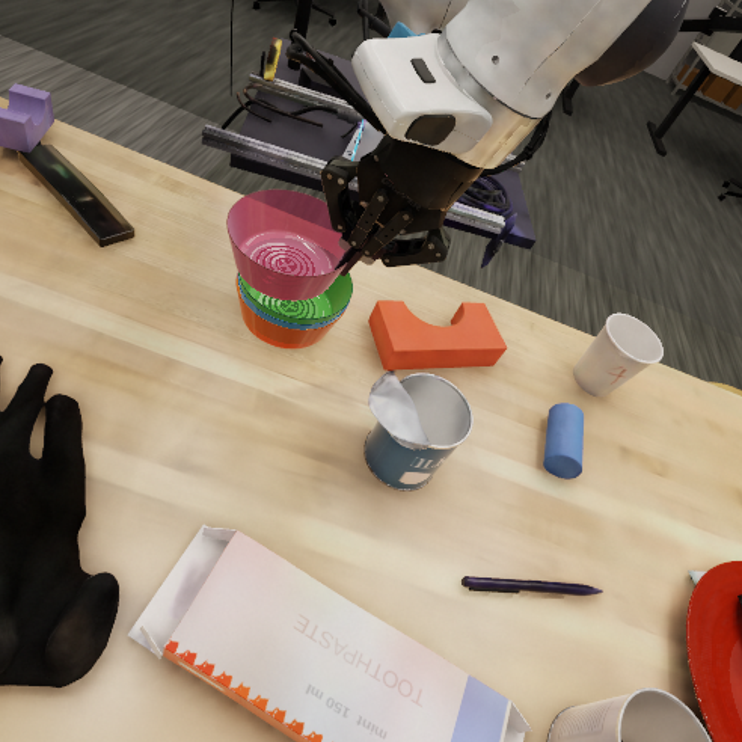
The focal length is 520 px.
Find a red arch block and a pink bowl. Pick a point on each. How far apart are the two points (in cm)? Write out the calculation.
Red arch block: pixel (469, 323), depth ≈ 62.8 cm
Pink bowl: pixel (266, 243), depth ≈ 53.0 cm
Offset in the image plane ≈ 23.6 cm
Depth offset = 62.8 - 53.0 = 9.8 cm
Distance = sqrt(offset in the image plane^2 + depth offset^2) = sqrt(23.6^2 + 9.8^2) = 25.6 cm
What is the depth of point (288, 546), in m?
0.43
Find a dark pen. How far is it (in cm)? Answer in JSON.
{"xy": [515, 585], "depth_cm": 45.6}
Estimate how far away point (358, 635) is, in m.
0.37
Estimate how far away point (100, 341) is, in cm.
49.1
